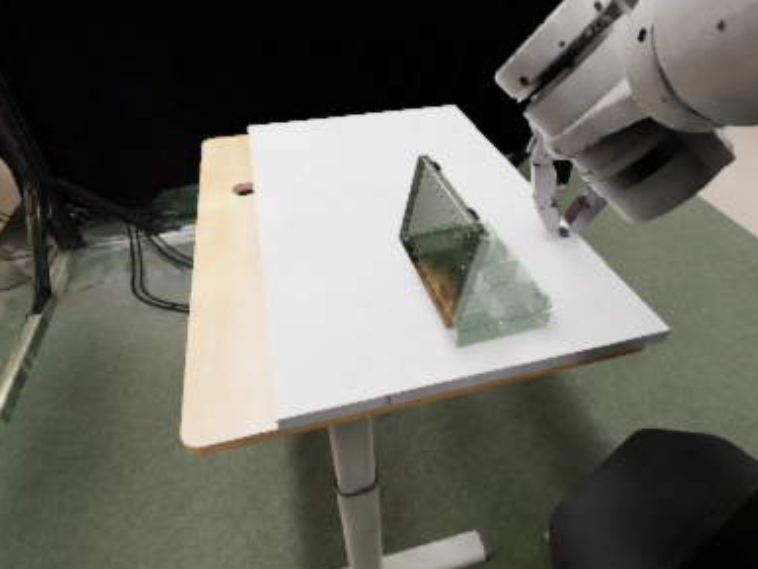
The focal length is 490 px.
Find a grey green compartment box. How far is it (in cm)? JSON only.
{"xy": [464, 251], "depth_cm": 52.7}
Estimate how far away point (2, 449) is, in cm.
124.1
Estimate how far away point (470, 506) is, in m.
1.143
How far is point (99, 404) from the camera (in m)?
1.350
